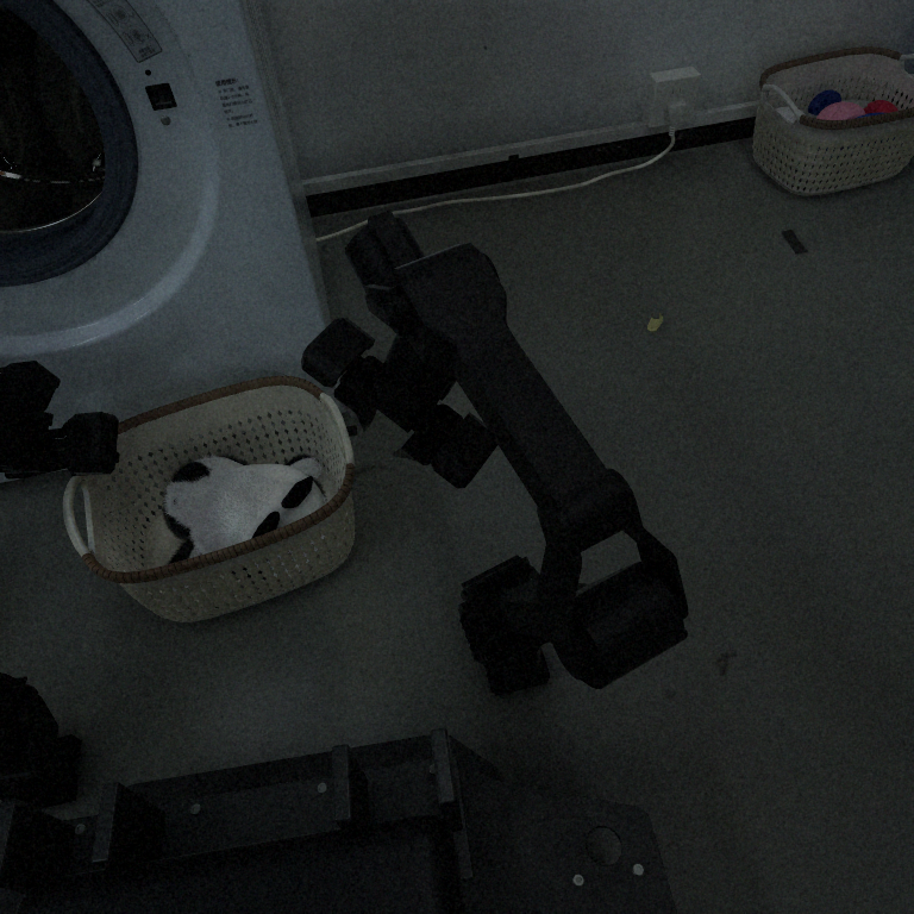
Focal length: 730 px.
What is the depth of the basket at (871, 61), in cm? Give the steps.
Actual span ≈ 26.9 cm
Opposite edges: (833, 51), (833, 192)
Apparent span = 192 − 51 = 141 px
Distance = focal length × actual span / apparent span = 730 × 26.9 / 141 = 139.3 cm
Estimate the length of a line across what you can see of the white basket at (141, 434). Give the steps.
Actual span ≈ 30.2 cm
Opposite edges: (76, 549), (353, 456)
Apparent span = √((353 − 76)² + (549 − 456)²) = 292 px
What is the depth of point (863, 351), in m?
1.08
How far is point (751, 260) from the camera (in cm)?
122.3
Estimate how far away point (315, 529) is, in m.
0.79
